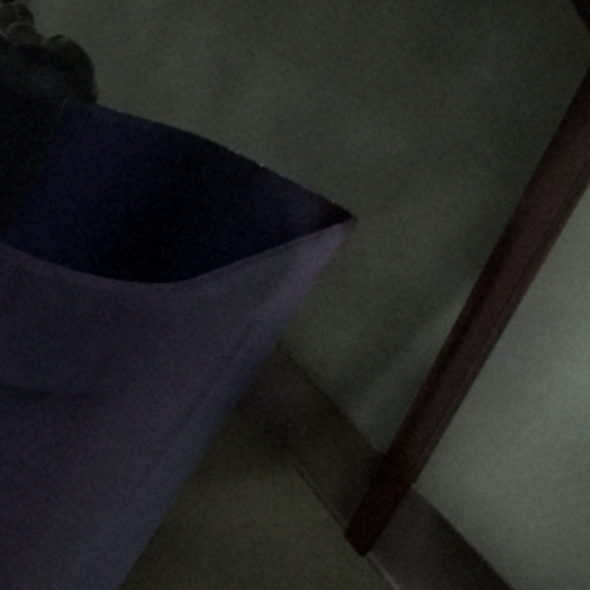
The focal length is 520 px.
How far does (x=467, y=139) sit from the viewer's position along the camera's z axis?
1.907ft

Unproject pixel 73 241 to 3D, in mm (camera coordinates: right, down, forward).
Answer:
(-114, -29, 268)

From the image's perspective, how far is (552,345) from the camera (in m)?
0.512

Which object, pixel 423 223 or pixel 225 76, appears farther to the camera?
pixel 225 76

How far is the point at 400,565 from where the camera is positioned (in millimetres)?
604

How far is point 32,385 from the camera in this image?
0.287 ft

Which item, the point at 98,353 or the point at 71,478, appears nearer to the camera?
the point at 98,353

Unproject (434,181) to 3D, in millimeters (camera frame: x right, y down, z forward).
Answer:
(168, -139, 608)

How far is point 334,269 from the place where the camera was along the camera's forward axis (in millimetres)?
705

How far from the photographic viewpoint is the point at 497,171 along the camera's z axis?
556 millimetres

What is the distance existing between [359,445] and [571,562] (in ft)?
0.782

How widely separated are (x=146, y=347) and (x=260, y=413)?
693 mm

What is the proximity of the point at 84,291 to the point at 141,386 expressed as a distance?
0.039 meters

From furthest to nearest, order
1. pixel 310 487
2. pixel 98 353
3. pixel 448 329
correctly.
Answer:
1. pixel 310 487
2. pixel 448 329
3. pixel 98 353

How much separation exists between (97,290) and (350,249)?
617mm

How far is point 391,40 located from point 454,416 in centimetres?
48.3

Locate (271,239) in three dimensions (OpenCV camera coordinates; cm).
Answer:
(-1.4, -3.4, 30.4)

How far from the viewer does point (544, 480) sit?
51.4 centimetres

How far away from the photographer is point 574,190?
46.0 centimetres

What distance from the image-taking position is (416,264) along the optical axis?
619 mm

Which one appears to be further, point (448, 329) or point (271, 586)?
point (448, 329)

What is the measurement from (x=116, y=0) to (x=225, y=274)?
1422 mm

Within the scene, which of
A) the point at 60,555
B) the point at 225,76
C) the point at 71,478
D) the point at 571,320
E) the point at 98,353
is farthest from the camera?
the point at 225,76
